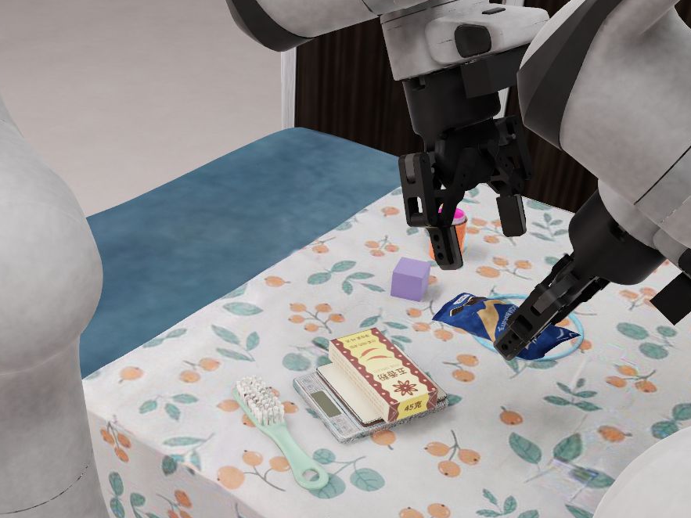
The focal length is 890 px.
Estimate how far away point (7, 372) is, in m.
0.449
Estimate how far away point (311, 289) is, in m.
1.085
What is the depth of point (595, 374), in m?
0.959
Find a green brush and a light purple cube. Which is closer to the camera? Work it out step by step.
Green brush: pixel (272, 424), depth ≈ 87.7 cm
Light purple cube: pixel (408, 271), depth ≈ 105.4 cm
Depths: 87.7 < 105.4
Closer to the camera: green brush
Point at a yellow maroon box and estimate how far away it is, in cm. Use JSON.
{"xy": [358, 357], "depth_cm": 91.0}
